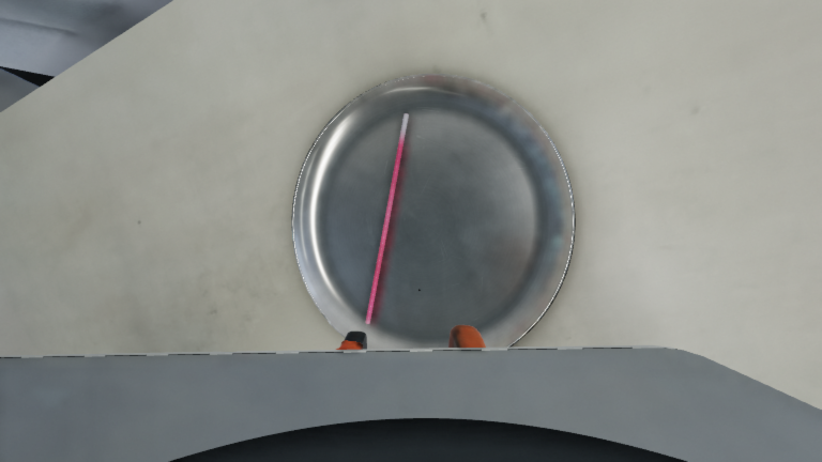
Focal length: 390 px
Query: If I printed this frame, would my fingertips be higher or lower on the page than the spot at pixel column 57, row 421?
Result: Higher.
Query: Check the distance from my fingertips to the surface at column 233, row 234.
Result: Approx. 35.2 cm.
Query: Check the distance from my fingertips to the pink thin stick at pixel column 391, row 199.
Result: Approx. 23.1 cm.
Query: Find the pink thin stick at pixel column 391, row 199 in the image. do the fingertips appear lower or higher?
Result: Lower.
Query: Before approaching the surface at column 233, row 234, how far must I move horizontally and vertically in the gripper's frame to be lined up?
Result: 19.6 cm to the left; 8.3 cm down.
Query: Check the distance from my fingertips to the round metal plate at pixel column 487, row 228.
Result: Approx. 21.1 cm.
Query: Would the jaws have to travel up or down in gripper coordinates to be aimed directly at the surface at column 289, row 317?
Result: Down.
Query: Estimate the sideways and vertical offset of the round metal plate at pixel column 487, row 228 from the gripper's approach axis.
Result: 6.7 cm to the right; 3.8 cm down.
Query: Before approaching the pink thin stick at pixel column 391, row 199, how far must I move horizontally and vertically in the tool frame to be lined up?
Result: 1.8 cm to the left; 2.3 cm down.
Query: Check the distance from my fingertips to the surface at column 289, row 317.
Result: Approx. 30.0 cm.
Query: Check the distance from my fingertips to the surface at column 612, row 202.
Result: Approx. 23.8 cm.
